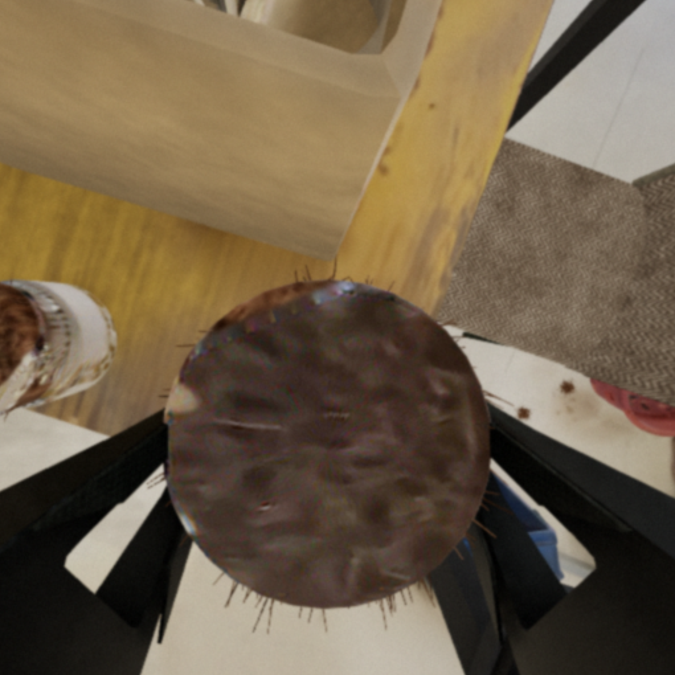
Operator: What's the range from the camera to the surface at (369, 385)?
Robot: I'd estimate 6.7 cm.
Operator: What's the range from the camera to the surface at (209, 331)?
Robot: I'd estimate 6.4 cm.
Operator: What's the range from the camera to the surface at (215, 352)?
Robot: I'd estimate 6.5 cm.
Operator: What's the range from the camera to the surface at (545, 638)?
Robot: I'd estimate 6.1 cm.
Operator: What's the range from the camera to the surface at (465, 254)?
Robot: I'd estimate 56.1 cm.
Operator: What's the range from the camera to the surface at (665, 413)?
Robot: I'd estimate 100.1 cm.
Operator: From where this photo was taken, how far away is the surface at (94, 138)?
Robot: 9.0 cm from the camera.
